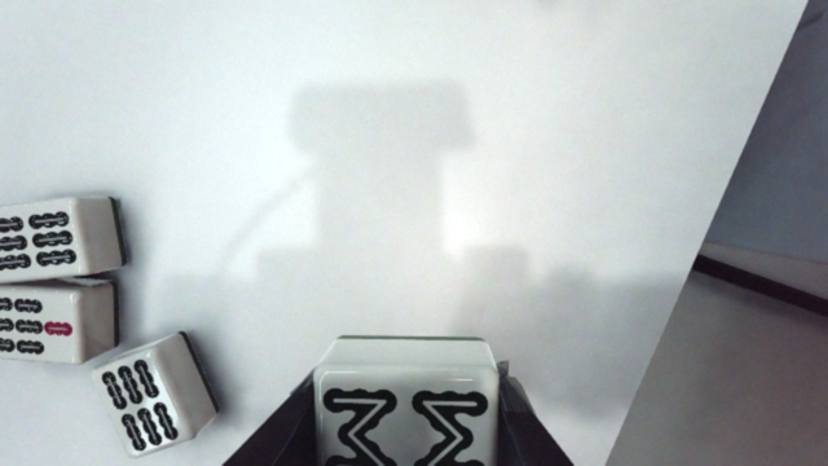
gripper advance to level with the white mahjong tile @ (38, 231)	5.4 centimeters
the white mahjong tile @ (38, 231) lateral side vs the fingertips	left
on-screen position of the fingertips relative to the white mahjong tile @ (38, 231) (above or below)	below
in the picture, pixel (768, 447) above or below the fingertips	below
